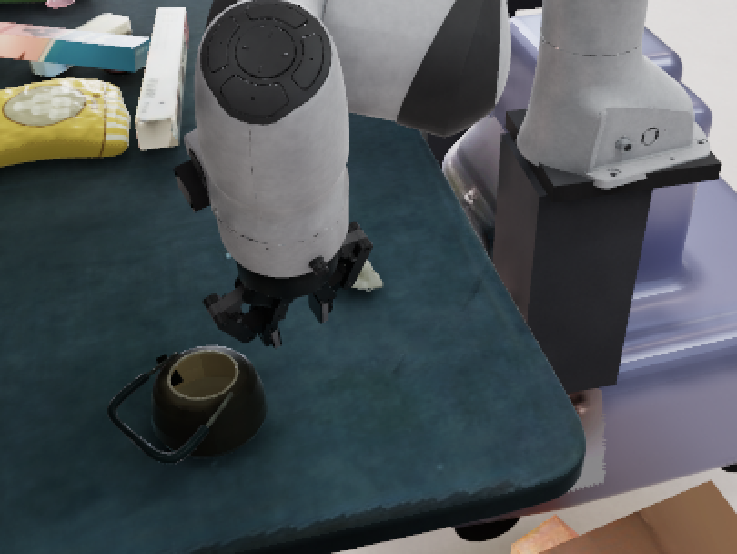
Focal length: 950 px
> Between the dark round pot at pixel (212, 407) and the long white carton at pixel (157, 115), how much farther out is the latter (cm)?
Around 38.2 centimetres
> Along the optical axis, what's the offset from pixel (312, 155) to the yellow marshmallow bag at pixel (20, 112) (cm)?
Around 61.4 centimetres
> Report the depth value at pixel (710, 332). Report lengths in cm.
Around 135.3 centimetres
